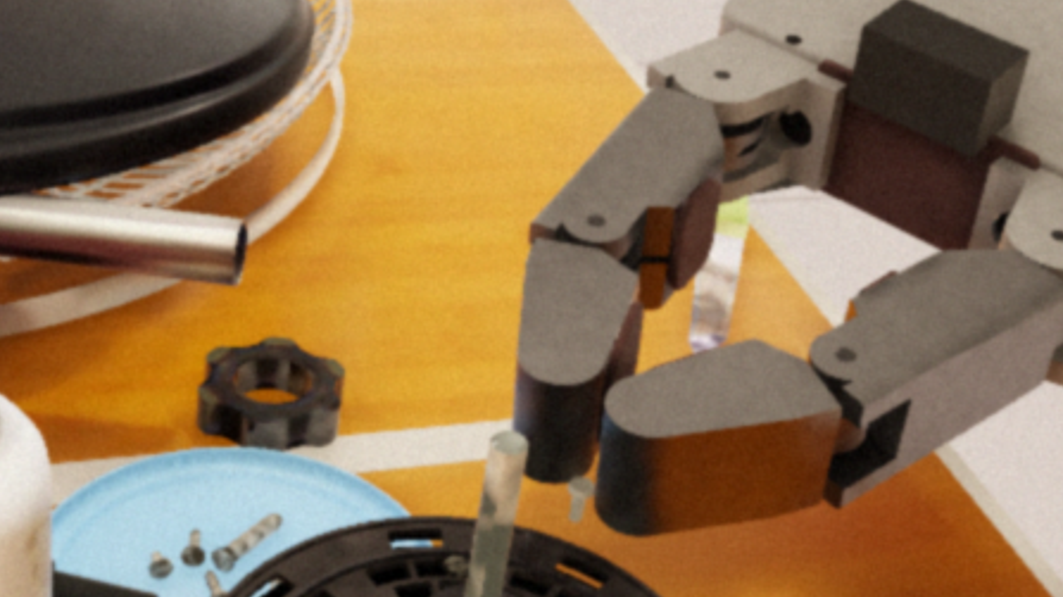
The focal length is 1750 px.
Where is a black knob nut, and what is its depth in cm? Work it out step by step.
Location: (250, 374)
Edge pixels: (202, 384), (342, 402)
Apparent span = √((342 - 202)² + (402 - 384)²) = 141 px
Real span ≈ 4.9 cm
Depth = focal length · real span / apparent span = 1750 · 4.9 / 141 = 60.8 cm
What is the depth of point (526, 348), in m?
0.411
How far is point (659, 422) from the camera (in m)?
0.395
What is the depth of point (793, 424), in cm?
39.9
